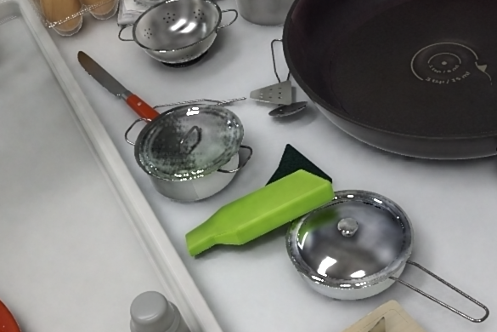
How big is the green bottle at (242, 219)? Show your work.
Actual size ≈ 13.0 cm
Edges: (186, 247), (326, 179)
Apparent size = √((326 − 186)² + (247 − 179)²) = 156 px
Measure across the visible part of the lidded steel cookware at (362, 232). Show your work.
Actual size ≈ 9.5 cm
Edges: (303, 271), (399, 209)
Apparent size = √((399 − 303)² + (271 − 209)²) = 114 px
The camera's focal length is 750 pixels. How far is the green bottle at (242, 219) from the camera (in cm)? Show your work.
Distance from the camera = focal length × actual size / apparent size = 750 × 13.0 / 156 = 62.5 cm
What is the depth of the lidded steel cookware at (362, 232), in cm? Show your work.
Distance from the camera = focal length × actual size / apparent size = 750 × 9.5 / 114 = 62.5 cm
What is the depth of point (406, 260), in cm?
57.7
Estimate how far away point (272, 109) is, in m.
0.753
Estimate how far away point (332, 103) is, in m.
0.732
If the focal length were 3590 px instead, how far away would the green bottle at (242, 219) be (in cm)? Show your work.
Distance from the camera = focal length × actual size / apparent size = 3590 × 13.0 / 156 = 299.2 cm
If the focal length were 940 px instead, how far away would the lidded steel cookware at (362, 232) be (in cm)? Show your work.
Distance from the camera = focal length × actual size / apparent size = 940 × 9.5 / 114 = 78.3 cm
